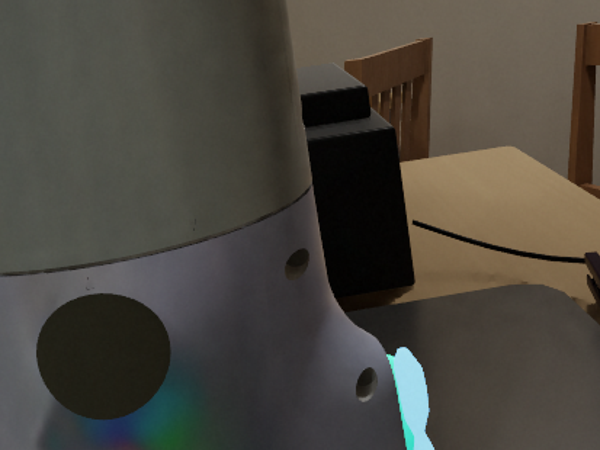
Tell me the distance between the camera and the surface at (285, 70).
8.4 in
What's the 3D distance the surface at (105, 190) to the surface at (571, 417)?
12.4 in
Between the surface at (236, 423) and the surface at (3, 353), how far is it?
2.2 in
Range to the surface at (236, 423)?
8.2 in
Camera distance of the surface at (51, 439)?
7.9 in
